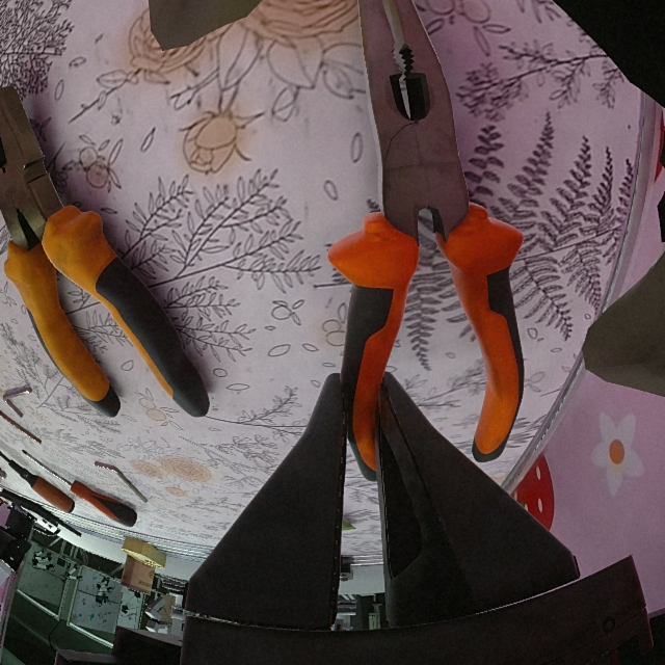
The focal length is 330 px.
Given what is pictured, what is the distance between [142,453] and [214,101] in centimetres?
21.9

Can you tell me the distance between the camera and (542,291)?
11.3cm

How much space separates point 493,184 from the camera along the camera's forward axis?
0.290 feet

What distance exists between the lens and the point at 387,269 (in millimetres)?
69

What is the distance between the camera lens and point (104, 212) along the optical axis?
9.1 cm

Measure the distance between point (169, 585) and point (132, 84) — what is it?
4.804 ft

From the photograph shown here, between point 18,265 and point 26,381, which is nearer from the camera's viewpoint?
point 18,265

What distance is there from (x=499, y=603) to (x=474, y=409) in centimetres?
14.1

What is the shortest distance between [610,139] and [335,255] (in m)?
0.111

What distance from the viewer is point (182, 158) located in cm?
8.3

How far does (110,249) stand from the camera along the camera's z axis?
0.312 ft

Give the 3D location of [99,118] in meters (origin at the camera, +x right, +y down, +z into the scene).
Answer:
(-0.075, -0.069, 0.070)

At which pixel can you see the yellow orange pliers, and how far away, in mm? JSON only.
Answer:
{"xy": [52, 227], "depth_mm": 74}

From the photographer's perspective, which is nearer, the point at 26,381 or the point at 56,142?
the point at 56,142

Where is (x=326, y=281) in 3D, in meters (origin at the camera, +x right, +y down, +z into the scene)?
(-0.002, -0.018, 0.112)

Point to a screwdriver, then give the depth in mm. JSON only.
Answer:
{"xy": [56, 495], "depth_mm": 282}

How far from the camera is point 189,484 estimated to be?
0.221 metres

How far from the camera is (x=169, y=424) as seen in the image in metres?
0.168

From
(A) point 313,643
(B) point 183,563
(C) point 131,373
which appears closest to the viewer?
(A) point 313,643
